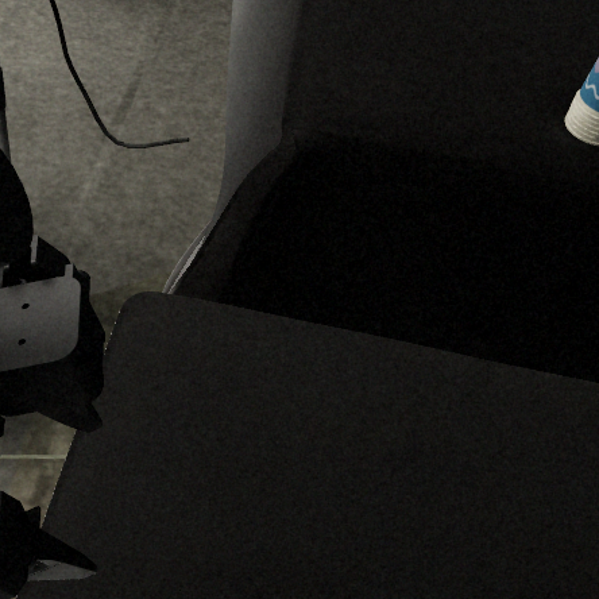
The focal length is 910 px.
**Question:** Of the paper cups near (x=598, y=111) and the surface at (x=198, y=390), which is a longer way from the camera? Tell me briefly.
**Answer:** Looks like the paper cups near (x=598, y=111).

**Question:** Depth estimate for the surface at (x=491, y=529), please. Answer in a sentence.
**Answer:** The surface at (x=491, y=529) sits about 76.6cm away.

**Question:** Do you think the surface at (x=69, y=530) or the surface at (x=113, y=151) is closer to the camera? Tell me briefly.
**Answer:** The surface at (x=69, y=530), I think.

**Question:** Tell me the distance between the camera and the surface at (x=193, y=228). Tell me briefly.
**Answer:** 213.5cm from the camera.

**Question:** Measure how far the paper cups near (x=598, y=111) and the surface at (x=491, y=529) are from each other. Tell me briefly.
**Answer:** Somewhere around 60.9cm.

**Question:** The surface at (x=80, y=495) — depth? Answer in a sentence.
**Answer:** It's 72.9cm away.

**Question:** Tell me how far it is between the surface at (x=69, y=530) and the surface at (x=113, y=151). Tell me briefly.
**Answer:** 168.0cm

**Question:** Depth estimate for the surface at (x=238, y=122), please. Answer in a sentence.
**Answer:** I'd say 129.2cm.

